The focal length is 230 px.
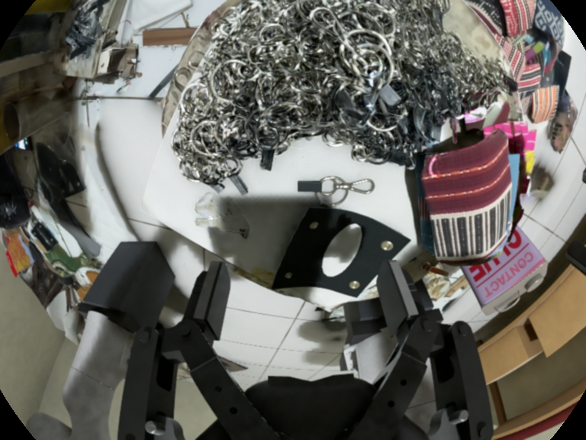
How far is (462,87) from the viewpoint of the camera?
0.123 meters

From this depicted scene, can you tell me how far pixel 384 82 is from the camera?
0.102m

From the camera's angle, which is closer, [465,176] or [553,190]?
[465,176]

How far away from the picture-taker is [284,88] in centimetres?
13.4

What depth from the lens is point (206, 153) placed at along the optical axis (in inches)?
6.47

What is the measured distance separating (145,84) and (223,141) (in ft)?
1.054

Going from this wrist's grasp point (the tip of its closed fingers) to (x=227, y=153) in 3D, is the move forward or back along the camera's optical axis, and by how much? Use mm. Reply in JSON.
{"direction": "forward", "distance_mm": 35}

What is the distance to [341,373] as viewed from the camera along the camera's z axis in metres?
1.202

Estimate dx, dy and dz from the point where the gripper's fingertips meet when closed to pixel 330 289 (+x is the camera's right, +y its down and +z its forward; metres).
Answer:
(0.040, 0.062, 0.155)

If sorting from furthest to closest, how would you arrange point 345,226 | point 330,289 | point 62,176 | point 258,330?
1. point 258,330
2. point 62,176
3. point 330,289
4. point 345,226

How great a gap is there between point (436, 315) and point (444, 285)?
0.239 meters

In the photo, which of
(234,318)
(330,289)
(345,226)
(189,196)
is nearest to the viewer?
(189,196)

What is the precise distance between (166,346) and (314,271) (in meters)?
0.202

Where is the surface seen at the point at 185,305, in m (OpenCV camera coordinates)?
(-0.384, 0.305, 0.730)

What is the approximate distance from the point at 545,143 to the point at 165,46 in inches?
34.77

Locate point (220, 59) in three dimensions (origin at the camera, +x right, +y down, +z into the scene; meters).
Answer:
(-0.050, -0.110, 0.129)

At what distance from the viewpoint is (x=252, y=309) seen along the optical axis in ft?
2.349

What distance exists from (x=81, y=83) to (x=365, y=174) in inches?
22.45

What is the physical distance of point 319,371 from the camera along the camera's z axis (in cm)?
116.4

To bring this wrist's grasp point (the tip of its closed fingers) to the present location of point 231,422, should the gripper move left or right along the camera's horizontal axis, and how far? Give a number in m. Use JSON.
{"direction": "left", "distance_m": 0.025}

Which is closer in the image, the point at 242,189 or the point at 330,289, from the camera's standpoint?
the point at 242,189

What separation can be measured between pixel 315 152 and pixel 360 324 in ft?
0.964

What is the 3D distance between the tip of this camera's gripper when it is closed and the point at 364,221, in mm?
117

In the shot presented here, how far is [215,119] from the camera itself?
0.152 metres

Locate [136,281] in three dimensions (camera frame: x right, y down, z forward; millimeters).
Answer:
(-358, 140, 437)

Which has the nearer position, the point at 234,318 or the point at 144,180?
the point at 144,180

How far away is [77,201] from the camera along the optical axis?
18.17 inches
